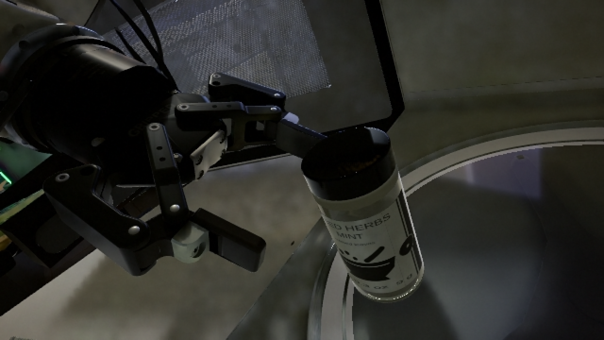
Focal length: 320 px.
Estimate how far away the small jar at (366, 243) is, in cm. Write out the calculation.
True size ~ 4.1 cm
Endpoints: (339, 253), (413, 227)
Size in pixels = sqrt((413 - 339)**2 + (253 - 227)**2) = 78 px
Distance from the camera = focal length * true size / size in pixels = 320 * 4.1 / 78 = 16.8 cm
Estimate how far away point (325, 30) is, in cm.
34.0
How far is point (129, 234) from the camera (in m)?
0.14
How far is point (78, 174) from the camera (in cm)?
15.3
